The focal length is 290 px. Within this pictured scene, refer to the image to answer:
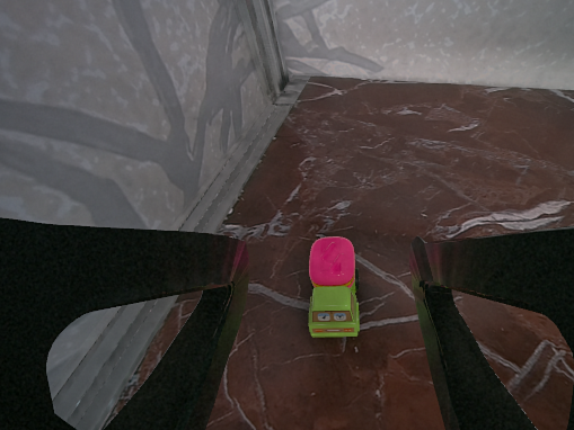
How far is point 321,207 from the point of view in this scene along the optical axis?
8.96 inches

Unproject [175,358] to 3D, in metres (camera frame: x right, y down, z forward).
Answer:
(-0.022, 0.030, 0.069)

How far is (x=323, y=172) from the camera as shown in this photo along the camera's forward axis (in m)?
0.251

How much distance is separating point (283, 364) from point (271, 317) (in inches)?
1.07

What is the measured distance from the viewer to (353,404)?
14.6cm

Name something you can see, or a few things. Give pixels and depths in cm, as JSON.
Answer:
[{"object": "green toy car", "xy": [329, 314], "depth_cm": 15.1}]

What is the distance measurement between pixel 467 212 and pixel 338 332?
5.09 inches

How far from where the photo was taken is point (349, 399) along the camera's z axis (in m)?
0.148

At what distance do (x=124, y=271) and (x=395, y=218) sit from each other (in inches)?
7.56

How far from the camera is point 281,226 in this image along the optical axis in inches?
8.85

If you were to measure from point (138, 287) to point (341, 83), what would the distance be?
1.140 ft

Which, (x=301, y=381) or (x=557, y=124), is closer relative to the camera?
(x=301, y=381)

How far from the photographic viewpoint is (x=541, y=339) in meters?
0.137

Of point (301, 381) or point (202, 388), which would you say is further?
point (301, 381)

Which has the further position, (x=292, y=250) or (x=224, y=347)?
(x=292, y=250)

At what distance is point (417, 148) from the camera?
0.245 metres

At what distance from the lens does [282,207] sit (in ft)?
0.775

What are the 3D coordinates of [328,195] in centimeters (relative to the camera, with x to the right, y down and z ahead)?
(3.7, -1.6, 23.4)
